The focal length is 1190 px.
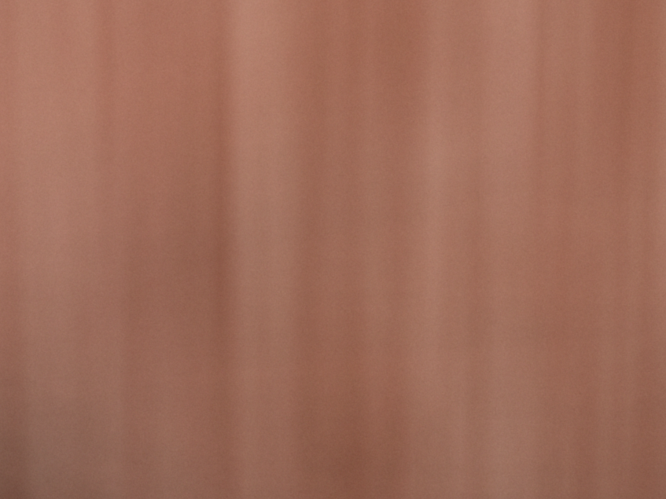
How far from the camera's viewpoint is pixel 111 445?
93 mm

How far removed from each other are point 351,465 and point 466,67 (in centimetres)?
3.2

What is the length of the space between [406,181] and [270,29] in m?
0.016

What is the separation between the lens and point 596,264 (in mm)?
93

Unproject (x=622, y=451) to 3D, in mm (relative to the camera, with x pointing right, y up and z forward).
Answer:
(23, -16, 94)

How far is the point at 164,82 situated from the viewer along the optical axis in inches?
3.55

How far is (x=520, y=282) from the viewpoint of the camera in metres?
0.093

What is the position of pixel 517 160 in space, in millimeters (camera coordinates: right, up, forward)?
(14, 7, 92)

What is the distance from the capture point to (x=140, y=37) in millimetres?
90

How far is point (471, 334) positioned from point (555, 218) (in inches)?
0.43

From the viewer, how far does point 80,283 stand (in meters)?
0.091

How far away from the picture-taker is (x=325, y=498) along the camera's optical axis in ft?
0.308

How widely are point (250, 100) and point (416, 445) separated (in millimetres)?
30

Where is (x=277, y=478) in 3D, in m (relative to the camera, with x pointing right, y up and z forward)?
(-0.004, -0.018, 0.093)

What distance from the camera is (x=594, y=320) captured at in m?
0.093

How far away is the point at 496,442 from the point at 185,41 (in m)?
0.039

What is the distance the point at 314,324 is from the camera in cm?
9.2

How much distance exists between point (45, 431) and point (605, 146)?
0.049 m
